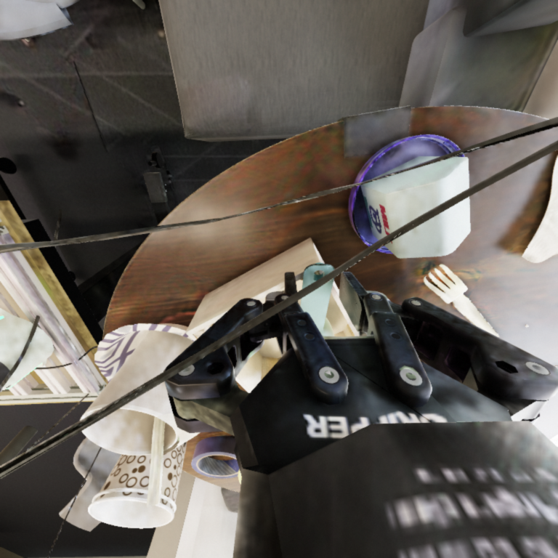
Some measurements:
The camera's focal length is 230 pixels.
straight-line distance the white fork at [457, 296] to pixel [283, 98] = 0.808 meters.
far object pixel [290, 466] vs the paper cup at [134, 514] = The paper cup at [134, 514].
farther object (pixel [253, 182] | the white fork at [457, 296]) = The white fork at [457, 296].
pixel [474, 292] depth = 0.255 meters.
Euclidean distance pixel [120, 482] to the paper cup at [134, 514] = 0.076 meters.
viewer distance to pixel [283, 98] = 0.742 meters.
